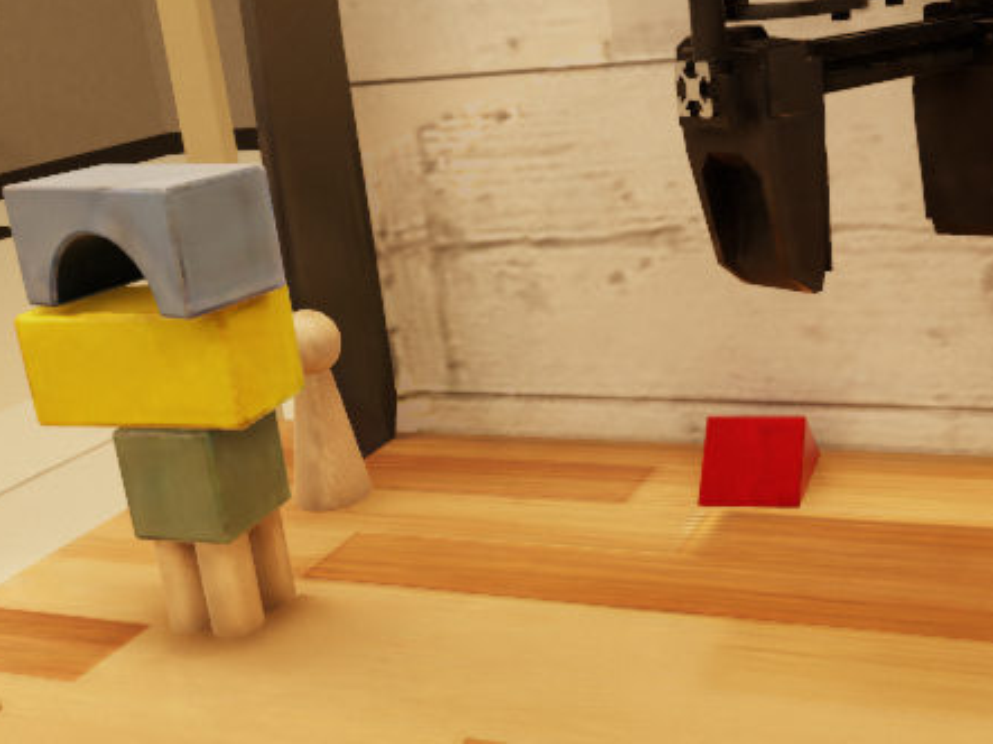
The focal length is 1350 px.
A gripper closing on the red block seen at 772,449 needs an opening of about 3.6 centimeters.
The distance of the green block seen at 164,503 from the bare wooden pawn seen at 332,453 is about 8.7 centimeters.
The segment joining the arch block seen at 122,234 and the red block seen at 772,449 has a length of 18.6 centimeters.
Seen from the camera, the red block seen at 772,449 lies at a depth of 38.6 centimeters.
